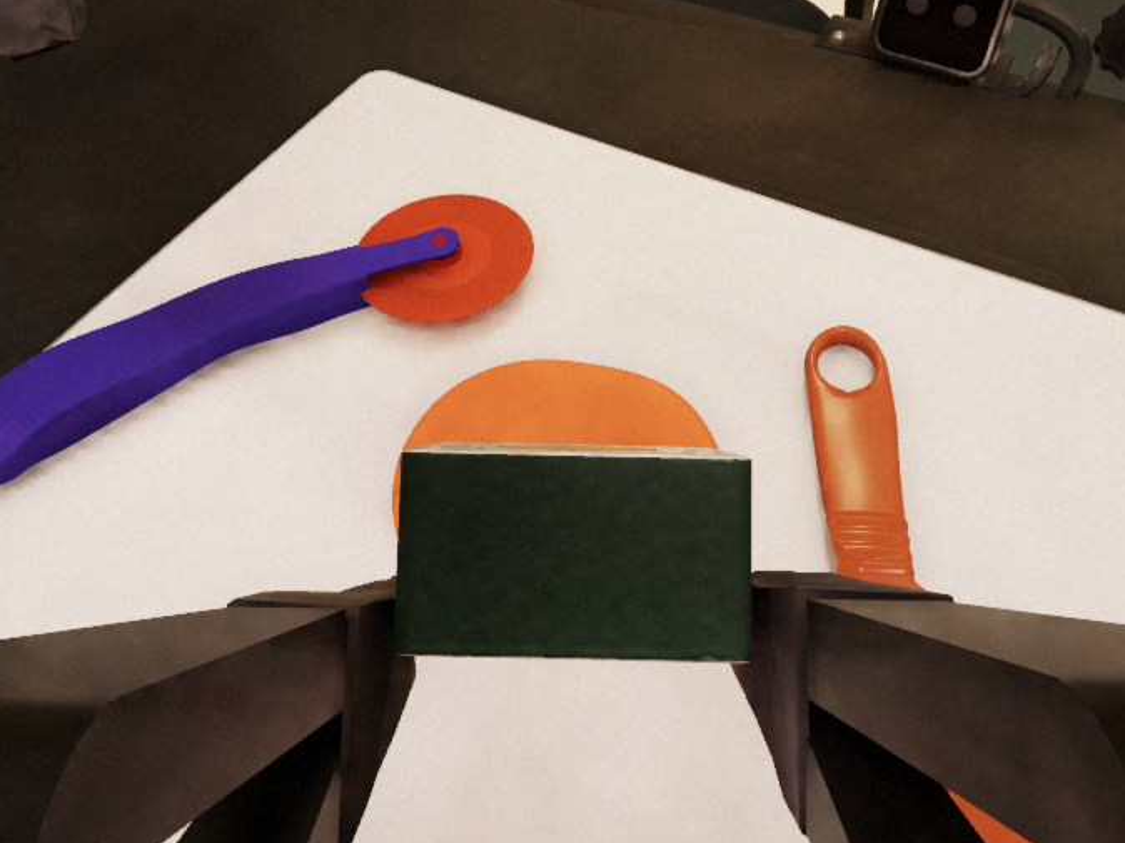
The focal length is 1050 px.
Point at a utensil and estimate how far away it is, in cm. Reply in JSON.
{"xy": [406, 276], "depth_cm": 33.9}
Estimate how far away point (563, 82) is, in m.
0.425
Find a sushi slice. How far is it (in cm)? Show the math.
Location: (663, 588)
Edges: (397, 548), (750, 556)
Apparent size = √((750 − 397)² + (556 − 548)²) = 353 px
Real size ≈ 3.6 cm
Depth = focal length × real size / apparent size = 1050 × 3.6 / 353 = 10.7 cm
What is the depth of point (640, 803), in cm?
23.5
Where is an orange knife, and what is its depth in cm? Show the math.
Location: (873, 533)
Edges: (816, 469), (899, 455)
Apparent size = √((899 − 816)² + (469 − 455)²) = 84 px
Real size ≈ 2.3 cm
Depth = focal length × real size / apparent size = 1050 × 2.3 / 84 = 28.8 cm
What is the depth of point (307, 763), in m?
0.100
